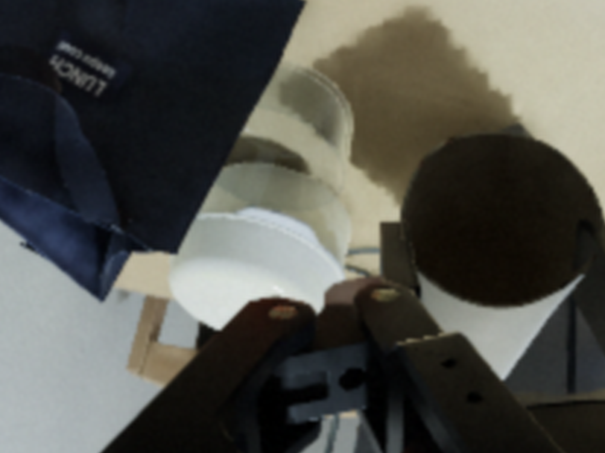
**In this image, which is closer: the spot at (510,165) or the navy bag located at (48,118)?**
The spot at (510,165)

**If you measured straight from the spot at (550,296) to the navy bag located at (48,118) with a ruler, what would you get? (Unit: inches) No need to be exact.**
14 inches

**Report the depth value at the spot at (550,296). (Unit: inches) No need to be exact.**
6 inches

**Tell me how far into the scene the spot at (211,363) sits, measured from the camera. (Unit: inches) No need to be exact.**
4 inches

